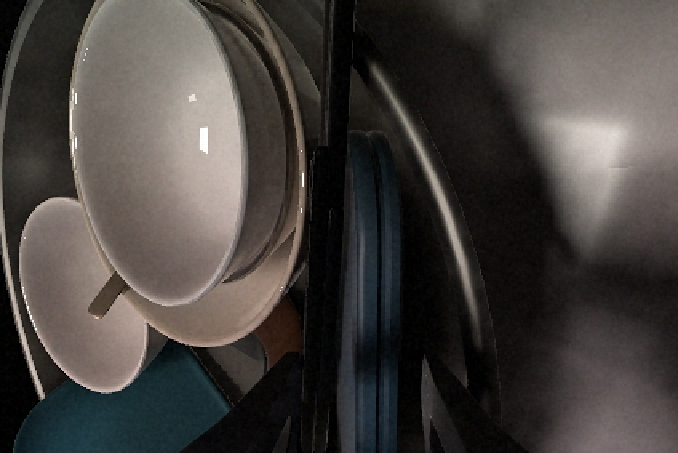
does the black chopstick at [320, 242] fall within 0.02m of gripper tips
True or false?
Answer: false
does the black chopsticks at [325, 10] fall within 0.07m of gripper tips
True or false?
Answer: false
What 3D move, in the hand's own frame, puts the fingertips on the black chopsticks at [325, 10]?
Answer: left by 0.009m, then up by 0.082m, then forward by 0.026m
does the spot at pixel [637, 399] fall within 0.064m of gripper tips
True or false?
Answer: false
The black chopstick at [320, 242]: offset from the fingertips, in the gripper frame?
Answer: left by 0.013m, then up by 0.020m, then forward by 0.031m
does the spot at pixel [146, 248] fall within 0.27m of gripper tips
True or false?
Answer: true
